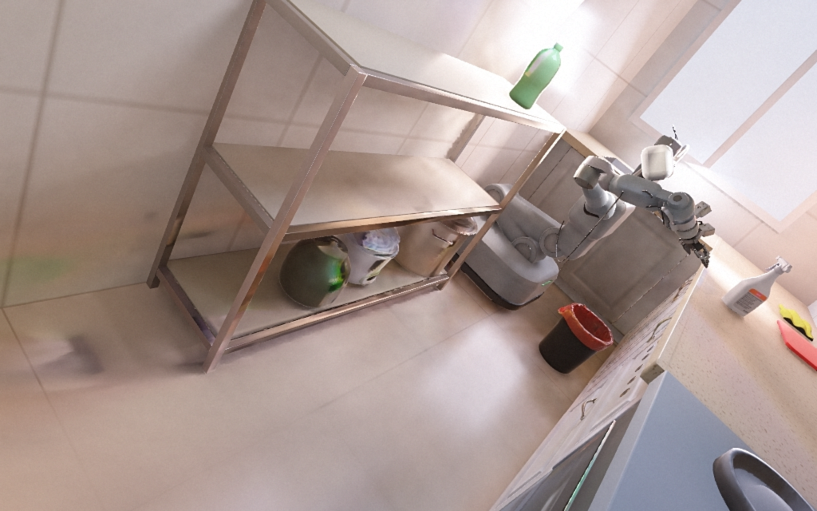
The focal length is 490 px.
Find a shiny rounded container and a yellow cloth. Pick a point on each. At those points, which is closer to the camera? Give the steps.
Shiny rounded container: pixel (309, 263), depth ≈ 155.9 cm
Yellow cloth: pixel (798, 322), depth ≈ 222.6 cm
Compare the depths: 155.9 < 222.6
Closer to the camera: shiny rounded container
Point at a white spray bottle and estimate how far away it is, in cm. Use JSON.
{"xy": [747, 296], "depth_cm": 173.2}
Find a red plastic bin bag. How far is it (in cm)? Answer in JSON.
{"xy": [599, 333], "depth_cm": 244.4}
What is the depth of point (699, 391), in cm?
104.8
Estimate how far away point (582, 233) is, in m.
2.371
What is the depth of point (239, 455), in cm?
124.9
